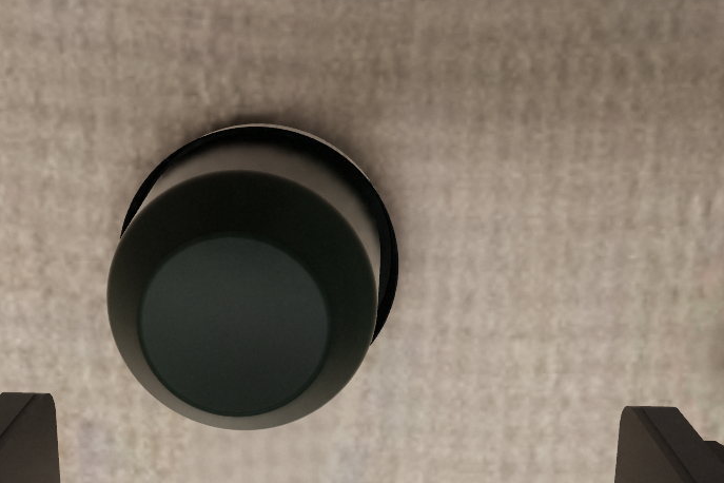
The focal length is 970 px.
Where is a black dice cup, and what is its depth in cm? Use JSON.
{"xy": [207, 274], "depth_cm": 23.1}
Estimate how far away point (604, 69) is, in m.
0.283
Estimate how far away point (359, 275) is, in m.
0.243
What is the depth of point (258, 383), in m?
0.238
